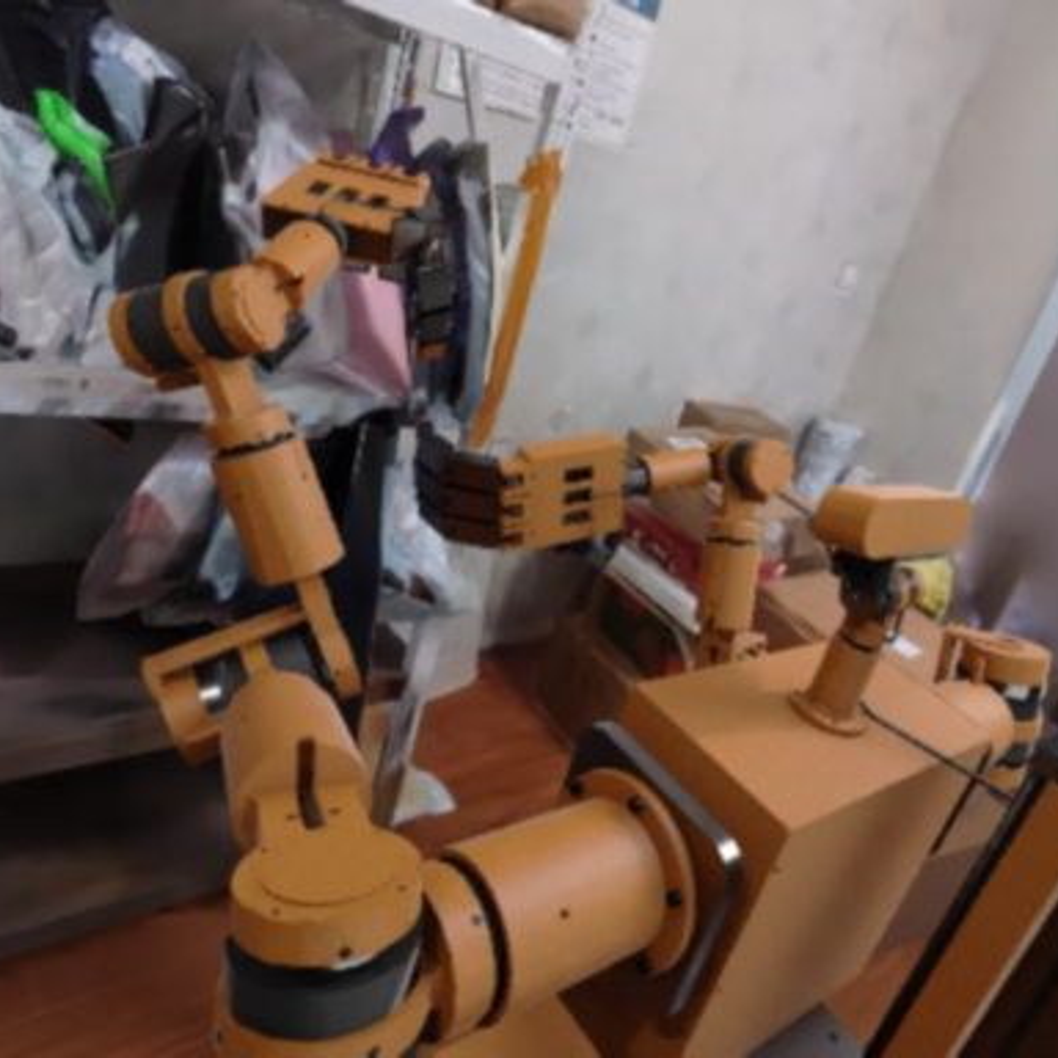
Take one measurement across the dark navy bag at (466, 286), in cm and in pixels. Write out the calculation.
Actual span ~ 36.3 cm
Edges: (464, 168), (470, 418)
Apparent span = sqrt((470 - 464)**2 + (418 - 168)**2) = 250 px
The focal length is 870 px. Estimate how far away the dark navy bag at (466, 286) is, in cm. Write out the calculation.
Distance = focal length * actual span / apparent span = 870 * 36.3 / 250 = 126.3 cm
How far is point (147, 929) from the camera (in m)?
1.505
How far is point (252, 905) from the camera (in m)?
0.414
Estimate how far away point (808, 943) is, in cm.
69.7
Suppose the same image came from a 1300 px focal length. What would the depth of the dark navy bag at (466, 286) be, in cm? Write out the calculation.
Distance = focal length * actual span / apparent span = 1300 * 36.3 / 250 = 188.8 cm
